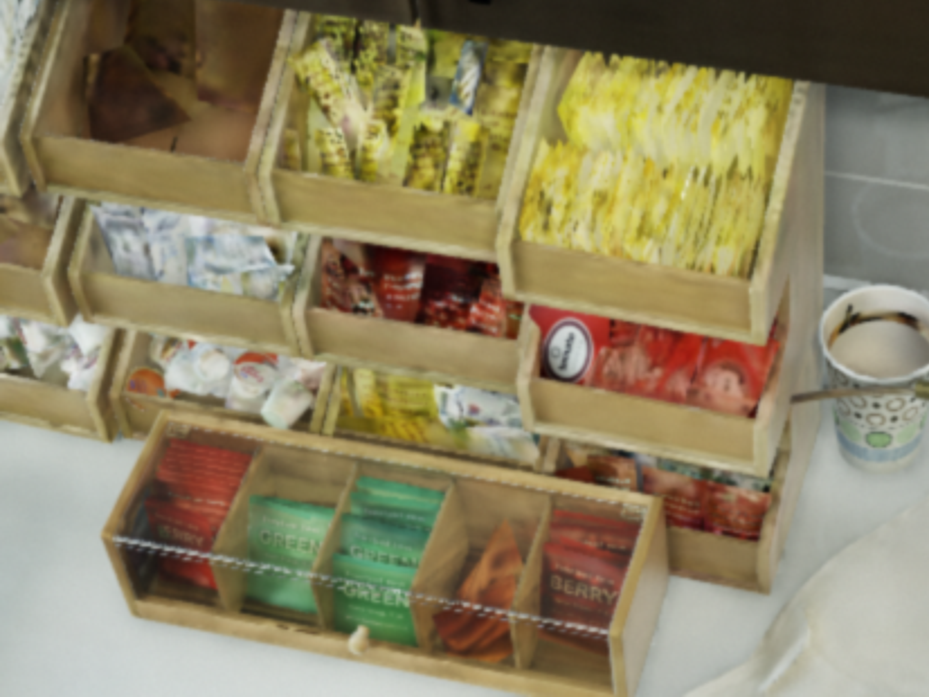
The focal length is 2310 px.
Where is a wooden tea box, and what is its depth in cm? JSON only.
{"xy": [388, 542], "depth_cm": 151.5}
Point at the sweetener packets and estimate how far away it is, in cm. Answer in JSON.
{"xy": [617, 221], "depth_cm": 137.8}
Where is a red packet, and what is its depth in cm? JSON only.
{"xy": [354, 293], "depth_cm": 154.5}
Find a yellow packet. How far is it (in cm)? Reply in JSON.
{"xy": [464, 174], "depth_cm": 144.9}
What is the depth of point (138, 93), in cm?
151.7
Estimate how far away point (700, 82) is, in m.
1.430
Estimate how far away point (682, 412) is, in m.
1.464
